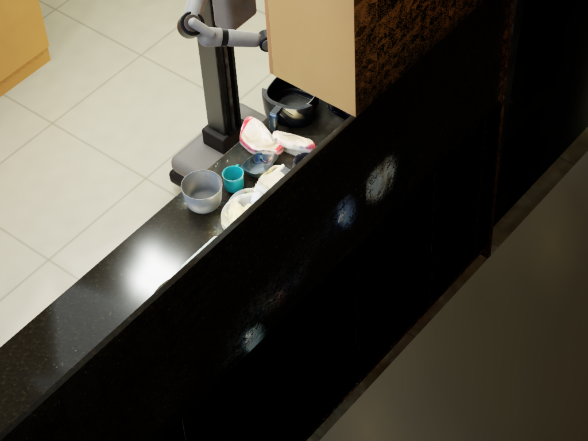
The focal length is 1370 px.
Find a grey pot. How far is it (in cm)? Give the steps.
Pixel: (203, 192)
Edge pixels: (201, 169), (201, 213)
Apparent size = 213 - 169 = 44 px
True size ≈ 15.5 cm
Depth = focal length * true size / apparent size = 1370 * 15.5 / 44 = 482.6 cm
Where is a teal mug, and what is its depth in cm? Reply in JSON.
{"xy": [235, 179], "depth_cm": 479.0}
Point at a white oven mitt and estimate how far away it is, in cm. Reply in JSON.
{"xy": [250, 129], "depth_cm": 493.5}
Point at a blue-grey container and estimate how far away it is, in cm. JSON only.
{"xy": [259, 161], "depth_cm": 484.0}
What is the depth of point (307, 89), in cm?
423.6
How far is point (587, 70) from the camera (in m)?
5.76
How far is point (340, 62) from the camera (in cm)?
404.3
